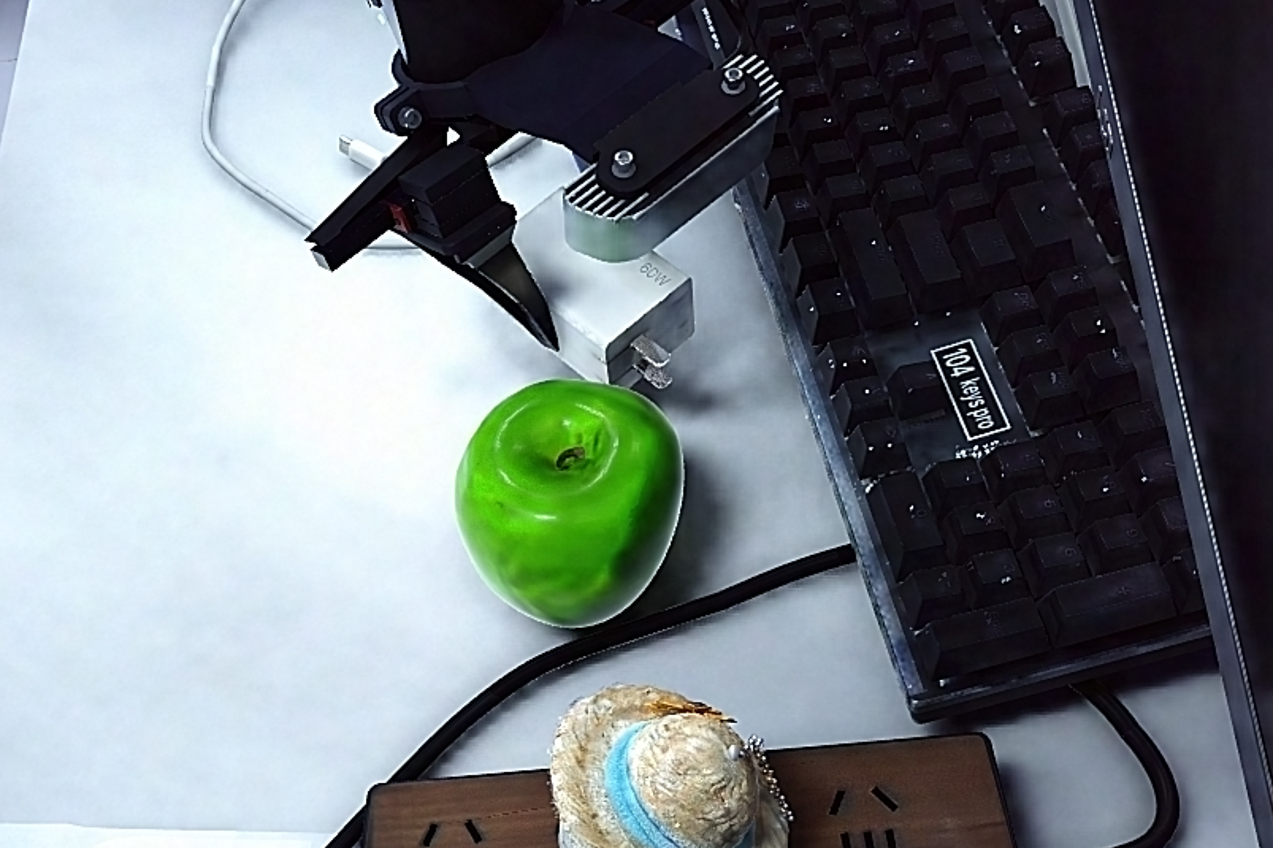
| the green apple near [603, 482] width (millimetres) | 75 |
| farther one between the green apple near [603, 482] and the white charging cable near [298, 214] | white charging cable |
